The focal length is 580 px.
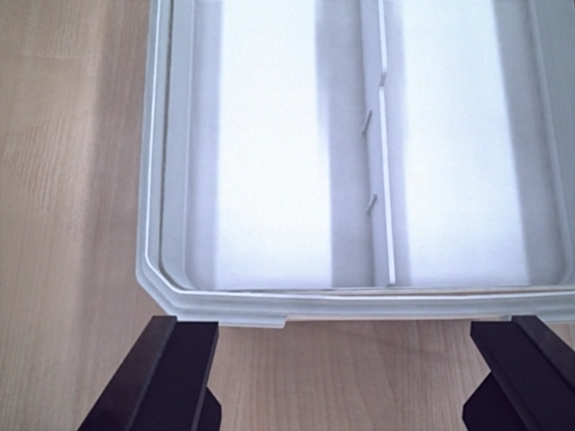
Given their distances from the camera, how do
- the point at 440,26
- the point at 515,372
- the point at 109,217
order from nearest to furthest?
the point at 515,372 < the point at 440,26 < the point at 109,217

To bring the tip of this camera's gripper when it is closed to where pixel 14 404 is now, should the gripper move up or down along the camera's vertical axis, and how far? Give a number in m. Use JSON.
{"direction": "down", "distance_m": 0.072}

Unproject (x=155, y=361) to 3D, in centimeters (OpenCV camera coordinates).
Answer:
(-2.0, 2.2, 8.8)

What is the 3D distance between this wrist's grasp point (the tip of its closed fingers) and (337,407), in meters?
0.211

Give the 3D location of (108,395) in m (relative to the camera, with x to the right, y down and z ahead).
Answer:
(-0.024, 0.025, 0.079)

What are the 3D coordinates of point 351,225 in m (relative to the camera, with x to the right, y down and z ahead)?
(0.026, 0.004, 0.236)

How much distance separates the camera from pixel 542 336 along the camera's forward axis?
0.095 m

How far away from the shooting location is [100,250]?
12.94 inches

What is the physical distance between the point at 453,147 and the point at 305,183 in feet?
0.214

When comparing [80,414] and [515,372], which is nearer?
[515,372]

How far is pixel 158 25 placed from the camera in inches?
8.14

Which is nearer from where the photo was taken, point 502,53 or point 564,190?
point 564,190

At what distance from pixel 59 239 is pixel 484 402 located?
0.283 metres

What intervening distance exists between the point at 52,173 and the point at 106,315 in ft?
0.301

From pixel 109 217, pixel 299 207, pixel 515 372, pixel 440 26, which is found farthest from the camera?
pixel 109 217

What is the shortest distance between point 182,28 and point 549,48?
154 mm

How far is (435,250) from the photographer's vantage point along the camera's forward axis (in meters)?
0.233

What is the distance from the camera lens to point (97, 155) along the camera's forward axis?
1.131 feet

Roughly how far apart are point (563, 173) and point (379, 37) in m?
0.093

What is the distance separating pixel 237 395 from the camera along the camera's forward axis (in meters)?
0.307

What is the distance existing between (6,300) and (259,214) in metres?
0.174

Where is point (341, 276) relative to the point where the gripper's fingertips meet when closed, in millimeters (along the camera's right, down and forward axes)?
(11, -3, 123)

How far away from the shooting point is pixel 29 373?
12.21 inches

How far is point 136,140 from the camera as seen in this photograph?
0.347m

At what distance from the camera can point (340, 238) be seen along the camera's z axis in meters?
0.235

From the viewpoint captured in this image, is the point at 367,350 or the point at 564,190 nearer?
the point at 564,190

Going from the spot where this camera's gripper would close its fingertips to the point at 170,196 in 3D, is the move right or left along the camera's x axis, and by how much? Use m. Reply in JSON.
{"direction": "left", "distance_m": 0.053}
